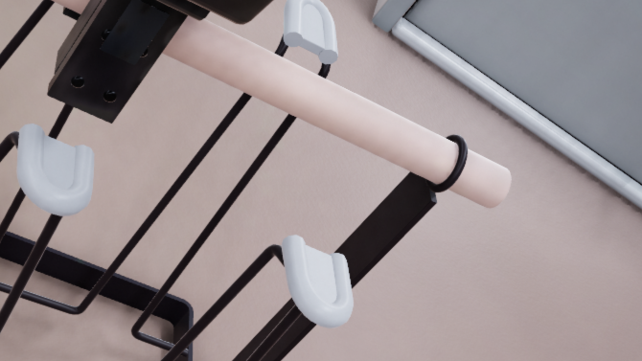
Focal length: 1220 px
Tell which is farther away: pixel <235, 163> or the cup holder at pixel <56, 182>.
That would be pixel <235, 163>.

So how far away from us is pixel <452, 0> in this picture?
It's roughly 0.790 metres from the lens.

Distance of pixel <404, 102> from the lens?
It's 0.757 metres away.

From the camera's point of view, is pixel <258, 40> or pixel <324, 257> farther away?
It's pixel <258, 40>.

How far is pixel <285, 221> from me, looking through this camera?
Looks like 0.605 metres.

